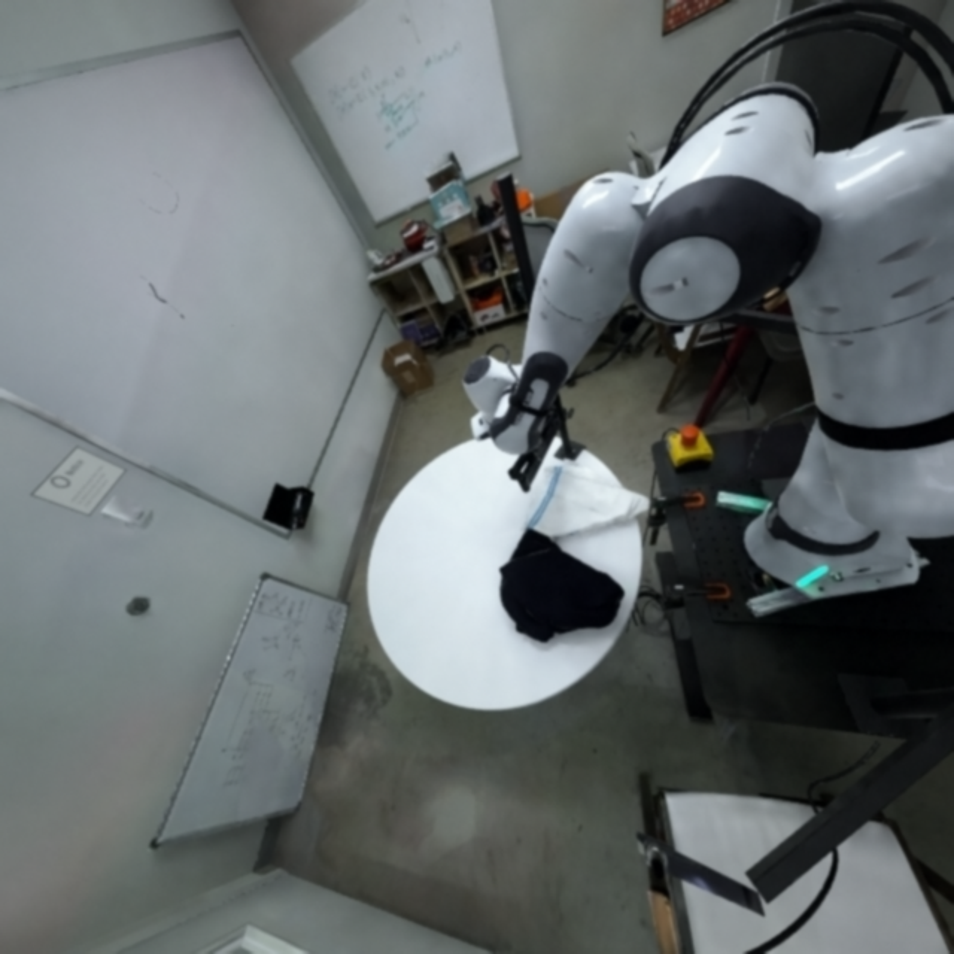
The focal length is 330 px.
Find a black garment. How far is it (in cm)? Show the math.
Location: (543, 595)
Endpoints: (502, 565), (601, 627)
Apparent size = √((601 − 502)² + (627 − 565)²) = 117 px
Physical size ≈ 28.3 cm
Distance from the camera = focal length × physical size / apparent size = 330 × 28.3 / 117 = 79.8 cm
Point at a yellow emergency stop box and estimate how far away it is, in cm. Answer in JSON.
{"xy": [702, 455], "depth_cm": 76.9}
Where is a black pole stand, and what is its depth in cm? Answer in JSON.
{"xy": [507, 201], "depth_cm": 57.0}
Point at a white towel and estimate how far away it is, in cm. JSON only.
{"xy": [577, 512], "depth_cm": 97.9}
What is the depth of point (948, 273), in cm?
23.0
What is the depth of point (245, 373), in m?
1.60
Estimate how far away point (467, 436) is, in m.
2.40
